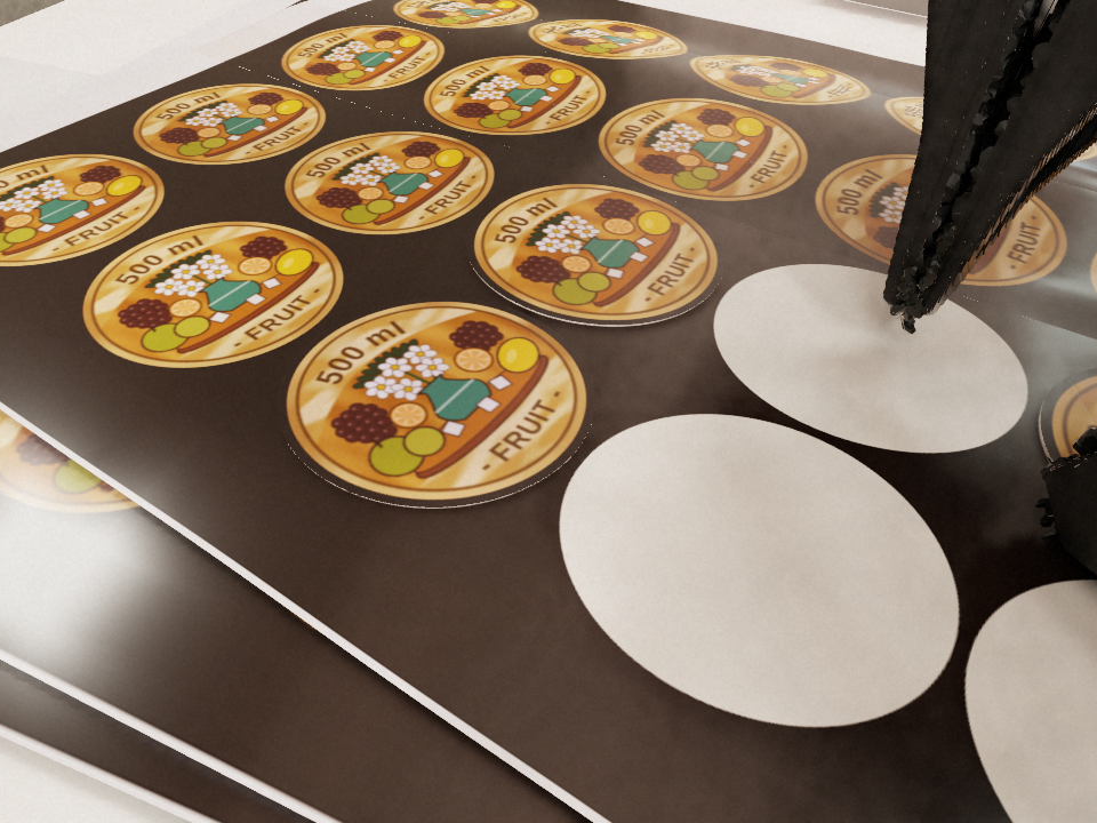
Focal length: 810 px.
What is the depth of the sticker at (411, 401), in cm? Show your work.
Physical size ≈ 6.3 cm
Endpoints: (276, 401), (595, 401)
Apparent size = 595 - 276 = 319 px
Distance from the camera = focal length * physical size / apparent size = 810 * 6.3 / 319 = 16.0 cm
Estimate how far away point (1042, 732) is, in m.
0.112
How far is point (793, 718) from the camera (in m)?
0.113
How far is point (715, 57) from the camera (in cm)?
29.6
